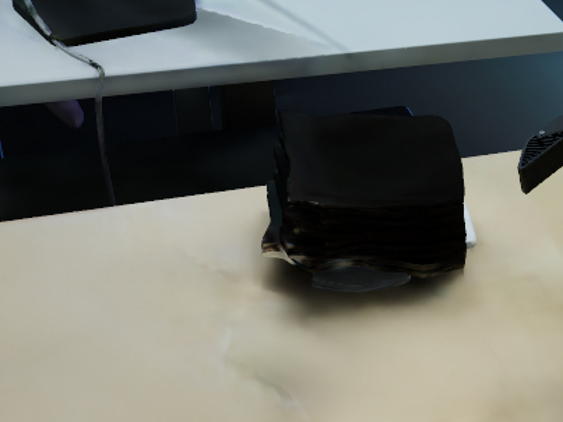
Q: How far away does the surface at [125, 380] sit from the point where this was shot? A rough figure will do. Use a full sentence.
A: In this image, the depth of the surface at [125, 380] is roughly 4 ft.
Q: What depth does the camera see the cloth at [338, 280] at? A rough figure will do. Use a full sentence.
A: From where the picture was taken, the cloth at [338, 280] is about 4 ft away.
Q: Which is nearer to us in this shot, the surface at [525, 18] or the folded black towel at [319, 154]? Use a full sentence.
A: In the comparison between the surface at [525, 18] and the folded black towel at [319, 154], the closer to the camera is the folded black towel at [319, 154].
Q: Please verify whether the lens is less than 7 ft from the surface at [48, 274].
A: Yes
